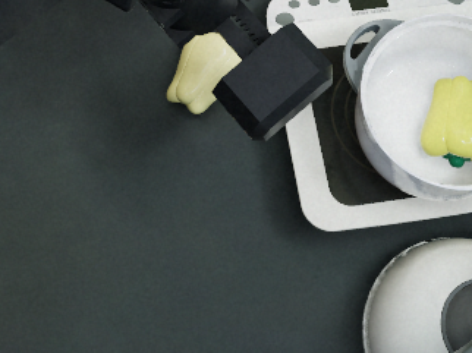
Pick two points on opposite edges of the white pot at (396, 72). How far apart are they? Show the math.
True span ≈ 12.0 cm
Edge pixels: (442, 13), (461, 199)
Span in pixels = sqrt((461 - 442)^2 + (199 - 13)^2) = 187 px
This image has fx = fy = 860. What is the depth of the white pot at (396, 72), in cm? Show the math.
Distance from the camera = focal length * true span / span in pixels = 860 * 12.0 / 187 = 55.2 cm
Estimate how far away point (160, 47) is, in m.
0.641
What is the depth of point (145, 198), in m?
0.597
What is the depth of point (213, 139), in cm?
61.4
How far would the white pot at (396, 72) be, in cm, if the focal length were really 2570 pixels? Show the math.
Distance from the camera = focal length * true span / span in pixels = 2570 * 12.0 / 187 = 164.9 cm
